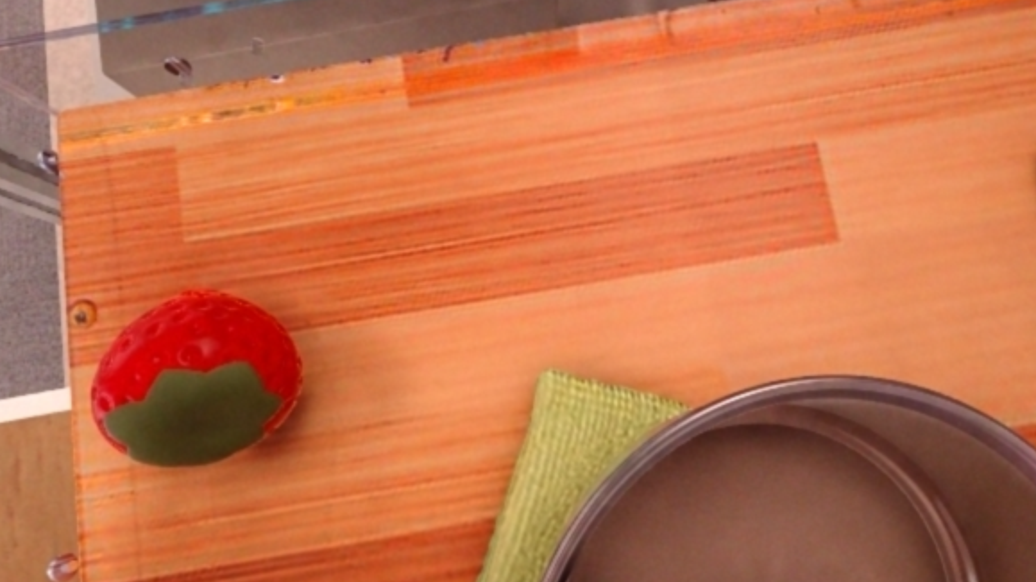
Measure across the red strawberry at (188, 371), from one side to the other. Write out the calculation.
Actual size ≈ 3.7 cm
Edge pixels: (153, 307), (233, 454)
Apparent size = √((233 − 153)² + (454 − 307)²) = 167 px
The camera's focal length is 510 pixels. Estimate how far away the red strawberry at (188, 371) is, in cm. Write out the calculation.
Depth = focal length × actual size ÷ apparent size = 510 × 3.7 ÷ 167 = 11.3 cm
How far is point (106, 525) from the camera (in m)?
0.137
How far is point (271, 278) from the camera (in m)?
0.144
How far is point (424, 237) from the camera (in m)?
0.146
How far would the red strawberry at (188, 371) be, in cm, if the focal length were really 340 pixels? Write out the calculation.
Depth = focal length × actual size ÷ apparent size = 340 × 3.7 ÷ 167 = 7.5 cm
